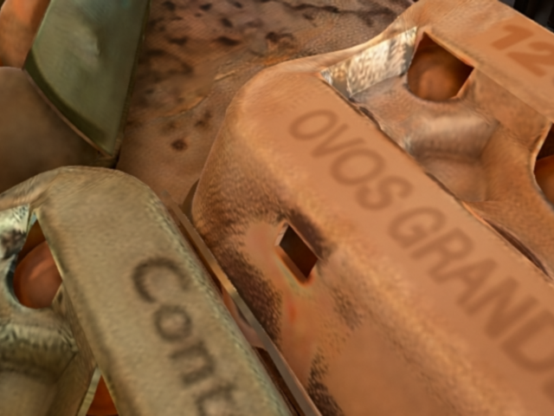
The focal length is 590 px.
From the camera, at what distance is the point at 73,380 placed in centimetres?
10.7

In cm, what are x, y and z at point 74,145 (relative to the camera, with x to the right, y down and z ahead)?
(-6.2, -1.9, 17.8)

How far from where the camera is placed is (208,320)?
0.108m

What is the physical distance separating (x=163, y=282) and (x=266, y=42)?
0.564 ft

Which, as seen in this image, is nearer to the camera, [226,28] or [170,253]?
[170,253]

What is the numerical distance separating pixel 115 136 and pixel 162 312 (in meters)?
0.092

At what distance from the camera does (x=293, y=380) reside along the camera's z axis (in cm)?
10.0

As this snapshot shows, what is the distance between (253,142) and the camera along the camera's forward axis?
0.408 feet

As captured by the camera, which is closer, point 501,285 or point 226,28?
point 501,285

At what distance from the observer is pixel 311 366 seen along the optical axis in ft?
0.402

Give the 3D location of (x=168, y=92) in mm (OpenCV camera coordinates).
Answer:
(-46, -49, 247)

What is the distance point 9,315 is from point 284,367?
0.057 m

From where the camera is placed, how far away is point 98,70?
0.614 feet

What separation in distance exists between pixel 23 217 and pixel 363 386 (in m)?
0.077

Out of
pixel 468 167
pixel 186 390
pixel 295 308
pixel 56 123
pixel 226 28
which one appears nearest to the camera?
pixel 186 390

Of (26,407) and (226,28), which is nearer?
(26,407)

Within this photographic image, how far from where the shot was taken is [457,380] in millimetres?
92

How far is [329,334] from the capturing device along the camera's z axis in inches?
4.53

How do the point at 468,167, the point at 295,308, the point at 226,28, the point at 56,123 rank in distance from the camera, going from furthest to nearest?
1. the point at 226,28
2. the point at 56,123
3. the point at 468,167
4. the point at 295,308

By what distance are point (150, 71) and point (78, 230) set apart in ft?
0.499

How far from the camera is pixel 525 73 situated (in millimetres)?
135

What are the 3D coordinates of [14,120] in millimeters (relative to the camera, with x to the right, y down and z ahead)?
(-74, -25, 164)
